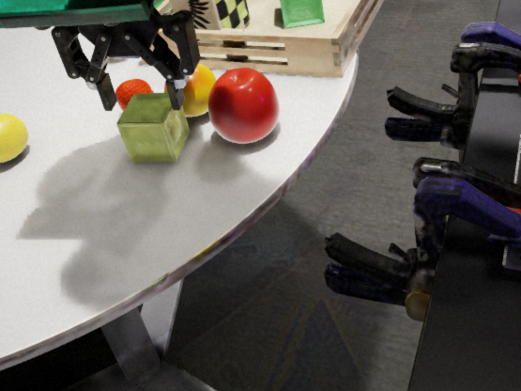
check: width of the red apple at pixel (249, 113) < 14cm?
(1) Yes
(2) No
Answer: 1
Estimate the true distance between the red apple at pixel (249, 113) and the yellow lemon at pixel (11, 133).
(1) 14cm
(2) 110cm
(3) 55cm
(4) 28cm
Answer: 4
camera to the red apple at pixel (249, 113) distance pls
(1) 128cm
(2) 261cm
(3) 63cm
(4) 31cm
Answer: 3
